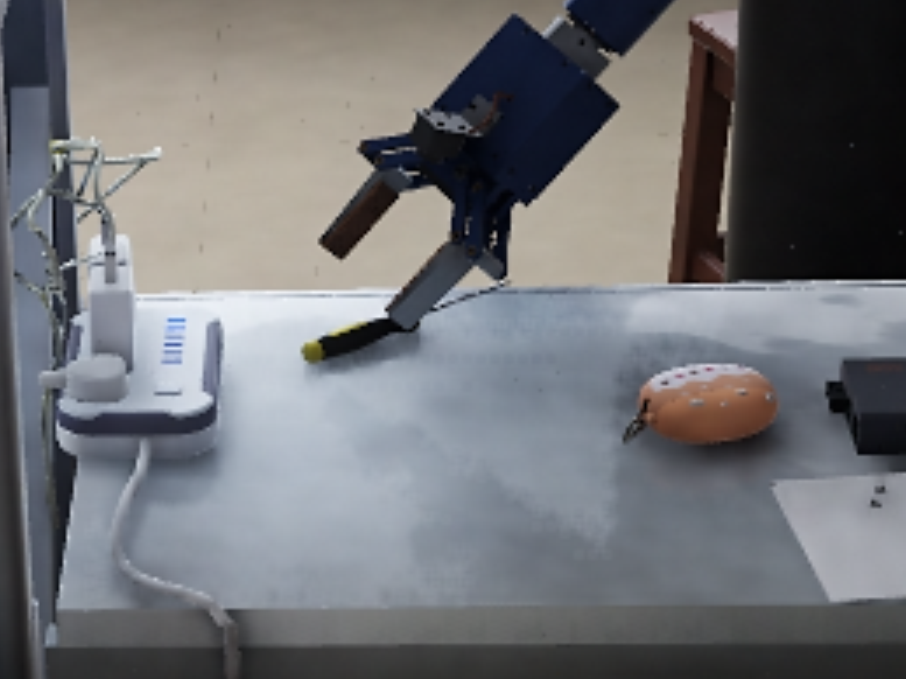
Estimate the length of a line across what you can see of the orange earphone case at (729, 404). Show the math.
Actual size: about 7.8 cm
Edges: (641, 404), (780, 404)
Apparent size = 780 - 641 = 139 px
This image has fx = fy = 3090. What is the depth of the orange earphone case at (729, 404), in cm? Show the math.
Distance from the camera = focal length * actual size / apparent size = 3090 * 7.8 / 139 = 173.4 cm
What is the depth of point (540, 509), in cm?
171.7
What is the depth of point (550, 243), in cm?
373.2
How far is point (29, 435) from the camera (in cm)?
190.0
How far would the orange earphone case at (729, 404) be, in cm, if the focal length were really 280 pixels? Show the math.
Distance from the camera = focal length * actual size / apparent size = 280 * 7.8 / 139 = 15.7 cm
